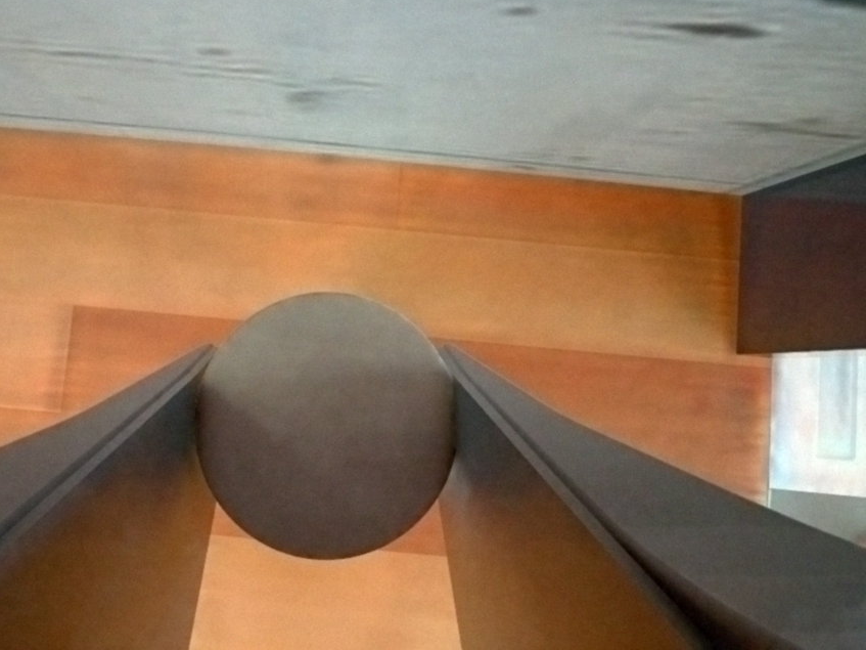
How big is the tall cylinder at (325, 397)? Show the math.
True span ≈ 2.9 cm
Opposite edges: (325, 291), (325, 559)
Span in the image = 559 - 291 = 268 px
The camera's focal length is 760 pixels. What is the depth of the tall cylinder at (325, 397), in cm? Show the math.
Depth = focal length * true span / span in the image = 760 * 2.9 / 268 = 8.2 cm
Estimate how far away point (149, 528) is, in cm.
6.8
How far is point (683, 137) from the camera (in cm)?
16.9
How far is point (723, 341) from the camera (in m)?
0.215
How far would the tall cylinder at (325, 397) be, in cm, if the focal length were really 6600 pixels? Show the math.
Depth = focal length * true span / span in the image = 6600 * 2.9 / 268 = 71.4 cm
